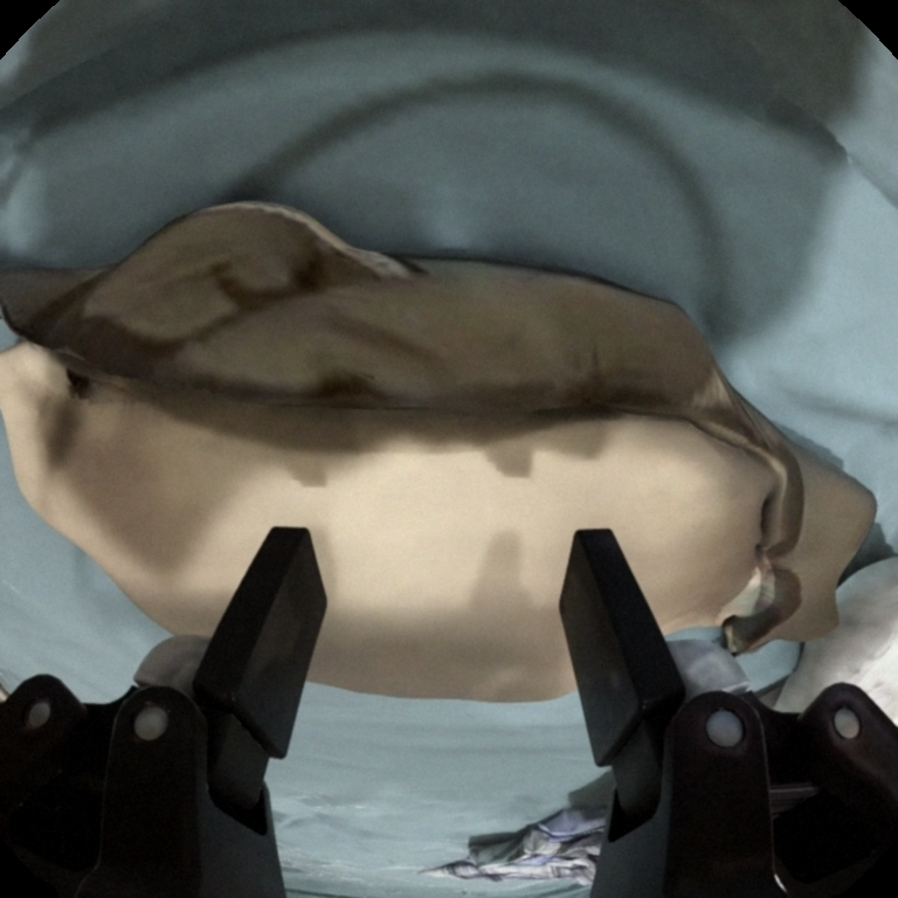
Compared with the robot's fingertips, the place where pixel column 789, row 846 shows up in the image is lower.
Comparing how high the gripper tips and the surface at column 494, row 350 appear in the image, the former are lower.
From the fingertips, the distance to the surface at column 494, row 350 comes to 4.2 centimeters.
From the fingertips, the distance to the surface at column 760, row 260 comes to 12.6 centimeters.
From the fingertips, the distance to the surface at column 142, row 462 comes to 9.5 centimeters.
